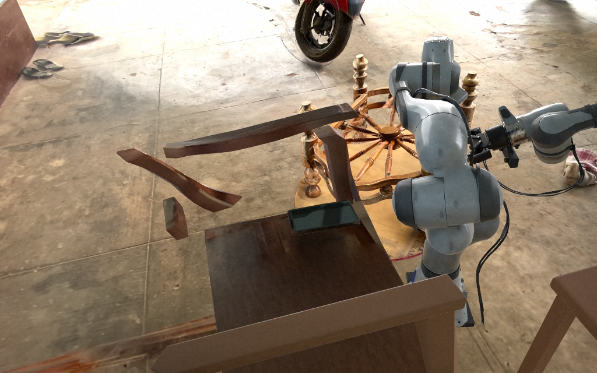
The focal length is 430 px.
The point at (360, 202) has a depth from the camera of 118.1 centimetres.
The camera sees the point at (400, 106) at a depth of 101.7 centimetres.
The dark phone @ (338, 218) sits 107.3 centimetres from the camera.
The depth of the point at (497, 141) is 132.3 centimetres.
